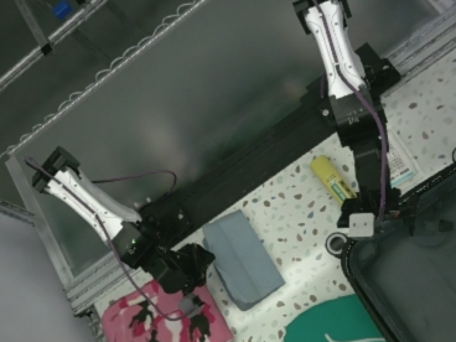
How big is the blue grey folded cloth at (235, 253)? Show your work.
Real size ≈ 22.4 cm
Edge pixels: (215, 220), (263, 299)
Size in the image = √((263 − 215)² + (299 − 220)²) = 92 px
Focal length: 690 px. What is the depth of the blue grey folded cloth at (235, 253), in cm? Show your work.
Depth = focal length × real size / size in the image = 690 × 22.4 / 92 = 168.0 cm
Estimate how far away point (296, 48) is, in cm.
173.4
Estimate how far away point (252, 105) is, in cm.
174.5
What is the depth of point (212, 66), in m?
1.820
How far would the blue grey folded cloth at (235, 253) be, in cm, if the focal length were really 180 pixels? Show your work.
Depth = focal length × real size / size in the image = 180 × 22.4 / 92 = 43.8 cm
